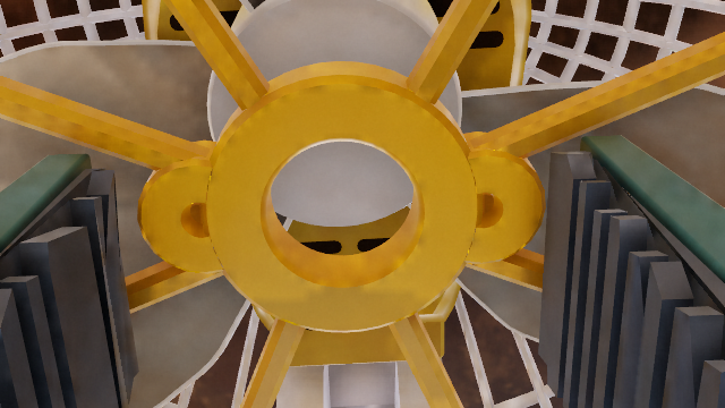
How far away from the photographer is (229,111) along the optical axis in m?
0.104

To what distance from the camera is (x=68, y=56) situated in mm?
128

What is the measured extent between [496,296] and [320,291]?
73mm

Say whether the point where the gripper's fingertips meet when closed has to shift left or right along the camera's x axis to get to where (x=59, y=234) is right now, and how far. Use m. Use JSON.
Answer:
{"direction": "left", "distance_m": 0.021}

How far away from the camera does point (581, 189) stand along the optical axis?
0.065 meters

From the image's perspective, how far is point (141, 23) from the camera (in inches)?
7.43

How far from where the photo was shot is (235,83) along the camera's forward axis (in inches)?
2.91

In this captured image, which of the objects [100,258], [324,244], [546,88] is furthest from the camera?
[324,244]

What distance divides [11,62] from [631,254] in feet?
0.360

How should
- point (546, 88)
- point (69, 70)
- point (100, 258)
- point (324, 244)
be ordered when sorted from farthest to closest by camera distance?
point (324, 244)
point (69, 70)
point (546, 88)
point (100, 258)

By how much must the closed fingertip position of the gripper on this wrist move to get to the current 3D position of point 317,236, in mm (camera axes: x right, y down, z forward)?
(-6, 0, 70)

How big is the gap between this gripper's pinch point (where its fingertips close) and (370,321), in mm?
9

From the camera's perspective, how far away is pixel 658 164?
0.222 ft

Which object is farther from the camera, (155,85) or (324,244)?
(324,244)

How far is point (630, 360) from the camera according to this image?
2.17 inches

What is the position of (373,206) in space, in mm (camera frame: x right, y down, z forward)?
(2, 0, 111)

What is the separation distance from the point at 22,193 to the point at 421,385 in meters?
0.048

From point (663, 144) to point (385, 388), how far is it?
0.114 metres

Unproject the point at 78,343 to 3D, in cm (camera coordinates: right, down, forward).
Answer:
(-2.2, 1.1, 6.0)

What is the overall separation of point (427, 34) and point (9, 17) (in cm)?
13.0

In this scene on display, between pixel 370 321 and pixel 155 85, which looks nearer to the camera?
pixel 370 321

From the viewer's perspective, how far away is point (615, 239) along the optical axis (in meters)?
0.057

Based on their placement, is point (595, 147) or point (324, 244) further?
point (324, 244)

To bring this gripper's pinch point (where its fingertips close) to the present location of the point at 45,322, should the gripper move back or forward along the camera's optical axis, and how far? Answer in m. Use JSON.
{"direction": "back", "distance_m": 0.026}

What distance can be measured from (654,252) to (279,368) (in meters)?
0.047

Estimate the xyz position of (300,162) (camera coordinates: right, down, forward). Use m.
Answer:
(-0.009, -0.006, 0.108)

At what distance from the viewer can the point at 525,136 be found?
7.7cm
